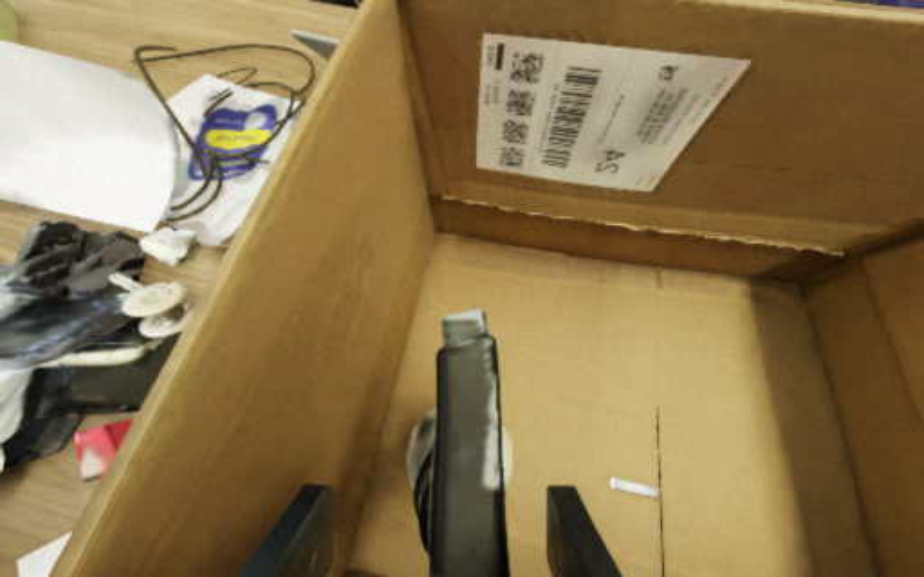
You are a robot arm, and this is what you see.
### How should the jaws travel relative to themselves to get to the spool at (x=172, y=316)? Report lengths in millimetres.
313 left / 20 up / 253 forward

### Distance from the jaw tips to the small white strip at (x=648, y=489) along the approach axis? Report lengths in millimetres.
197

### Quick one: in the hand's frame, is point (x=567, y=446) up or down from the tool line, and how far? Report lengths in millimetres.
103 down

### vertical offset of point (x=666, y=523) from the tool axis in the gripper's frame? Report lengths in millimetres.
161 down

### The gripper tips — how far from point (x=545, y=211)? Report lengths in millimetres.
276

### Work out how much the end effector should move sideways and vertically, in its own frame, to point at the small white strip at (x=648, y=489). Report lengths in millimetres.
181 right / 136 down

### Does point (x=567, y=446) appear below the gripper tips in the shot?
Nope.

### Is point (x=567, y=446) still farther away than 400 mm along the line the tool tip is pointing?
Nope.

